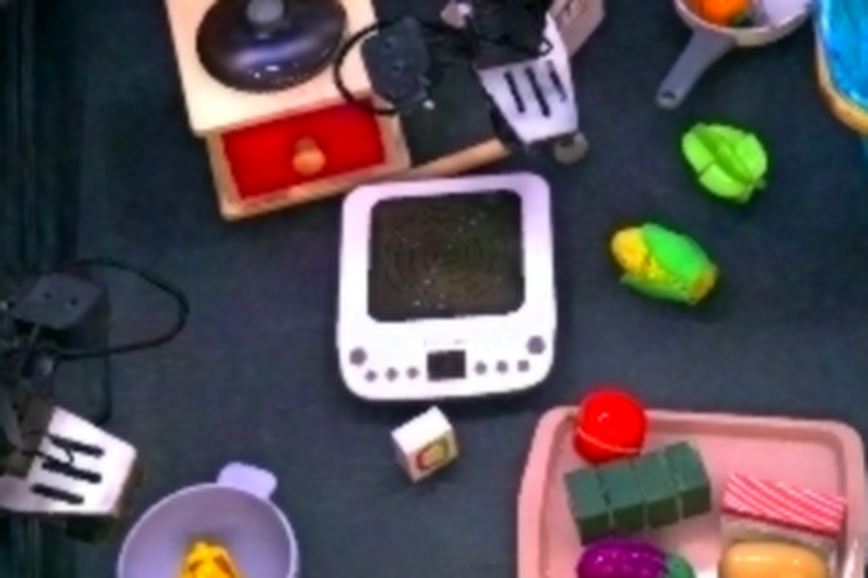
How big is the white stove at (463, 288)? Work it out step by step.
Actual size ~ 15.2 cm
Opposite edges: (339, 294), (552, 284)
Size in pixels = sqrt((552 - 339)**2 + (294 - 284)**2) = 213 px
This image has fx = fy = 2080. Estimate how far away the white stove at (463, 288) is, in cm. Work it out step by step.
Distance from the camera = focal length * actual size / size in pixels = 2080 * 15.2 / 213 = 148.4 cm
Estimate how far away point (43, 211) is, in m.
1.628
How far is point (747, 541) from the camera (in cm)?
136.1
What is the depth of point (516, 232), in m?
1.504
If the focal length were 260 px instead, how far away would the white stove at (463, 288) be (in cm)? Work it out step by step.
Distance from the camera = focal length * actual size / size in pixels = 260 * 15.2 / 213 = 18.6 cm
